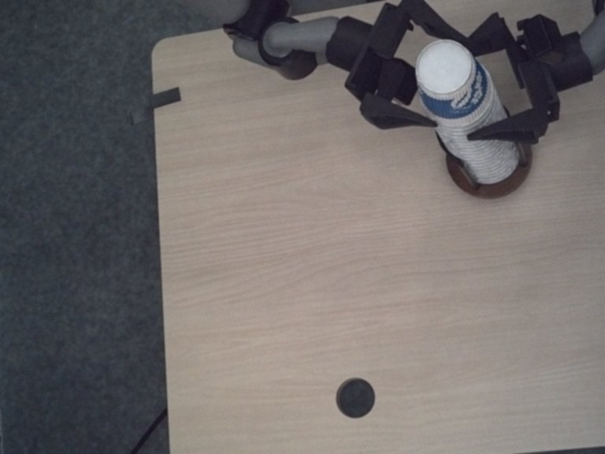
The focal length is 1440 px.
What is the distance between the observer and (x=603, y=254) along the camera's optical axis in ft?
5.701

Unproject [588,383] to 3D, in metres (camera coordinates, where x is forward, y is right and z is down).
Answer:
(1.712, 0.340, 0.186)

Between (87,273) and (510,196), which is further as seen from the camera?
(87,273)

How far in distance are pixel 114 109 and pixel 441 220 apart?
1.034m

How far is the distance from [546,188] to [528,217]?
0.136 ft

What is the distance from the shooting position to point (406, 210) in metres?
1.817

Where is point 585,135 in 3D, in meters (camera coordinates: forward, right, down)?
(1.773, 0.349, -0.113)

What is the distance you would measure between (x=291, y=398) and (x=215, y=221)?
0.256 m

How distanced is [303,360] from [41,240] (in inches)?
38.67

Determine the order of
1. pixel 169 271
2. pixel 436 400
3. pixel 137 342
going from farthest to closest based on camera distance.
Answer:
pixel 137 342 → pixel 169 271 → pixel 436 400

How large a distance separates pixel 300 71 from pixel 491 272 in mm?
378

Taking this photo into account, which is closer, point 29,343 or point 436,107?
point 436,107

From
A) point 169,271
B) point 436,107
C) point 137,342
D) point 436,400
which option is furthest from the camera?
point 137,342

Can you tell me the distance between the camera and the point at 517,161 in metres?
1.775

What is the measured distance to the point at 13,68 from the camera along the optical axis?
2.747 m

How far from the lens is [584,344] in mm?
1722

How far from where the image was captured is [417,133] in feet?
6.015

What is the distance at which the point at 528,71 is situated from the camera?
150.9 centimetres

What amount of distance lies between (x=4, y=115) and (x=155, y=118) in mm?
875

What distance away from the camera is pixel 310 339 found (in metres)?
1.819

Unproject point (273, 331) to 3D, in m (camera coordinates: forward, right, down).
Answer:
(1.834, -0.037, 0.133)

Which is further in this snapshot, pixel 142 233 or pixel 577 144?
pixel 142 233

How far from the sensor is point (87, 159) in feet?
8.742
